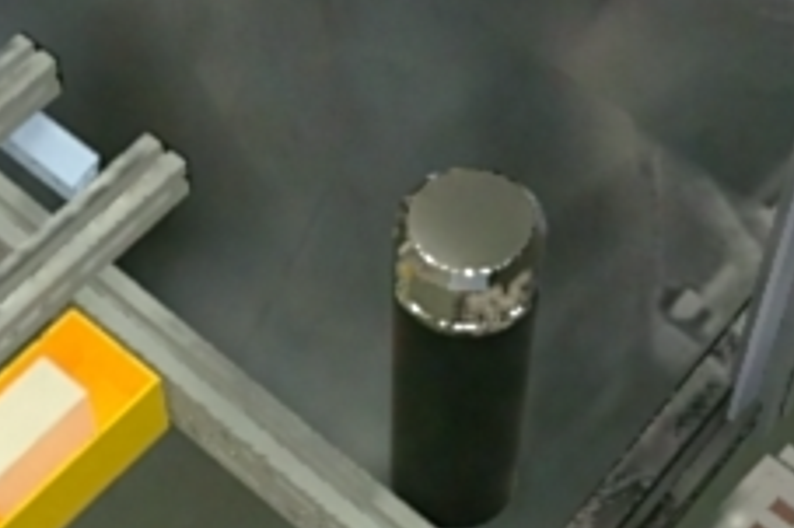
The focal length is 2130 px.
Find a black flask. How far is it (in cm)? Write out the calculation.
Location: (466, 480)
Opposite edges: (392, 348), (531, 350)
Apparent size = sqrt((531 - 392)^2 + (350 - 348)^2) = 139 px
Physical size: about 6.4 cm
Depth = focal length * physical size / apparent size = 2130 * 6.4 / 139 = 98.1 cm
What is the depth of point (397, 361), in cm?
100.9
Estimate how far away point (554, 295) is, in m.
1.190
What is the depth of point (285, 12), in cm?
129.8
